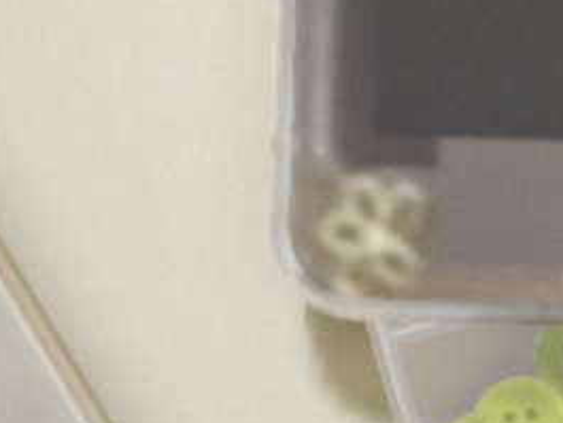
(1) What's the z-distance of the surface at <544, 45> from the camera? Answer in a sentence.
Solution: Judging by eye, the surface at <544, 45> is 16.8 centimeters from the camera.
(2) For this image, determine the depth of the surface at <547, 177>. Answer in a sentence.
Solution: Along the camera's viewing axis, the surface at <547, 177> is 16.7 centimeters out.
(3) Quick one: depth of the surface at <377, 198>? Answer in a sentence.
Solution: The z-distance from the camera to the surface at <377, 198> is 16.9 centimeters.
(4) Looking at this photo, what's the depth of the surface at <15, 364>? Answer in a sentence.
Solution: Along the camera's viewing axis, the surface at <15, 364> is 18.8 centimeters out.
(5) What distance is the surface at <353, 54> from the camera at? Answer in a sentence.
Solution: The z-distance from the camera to the surface at <353, 54> is 16.9 centimeters.
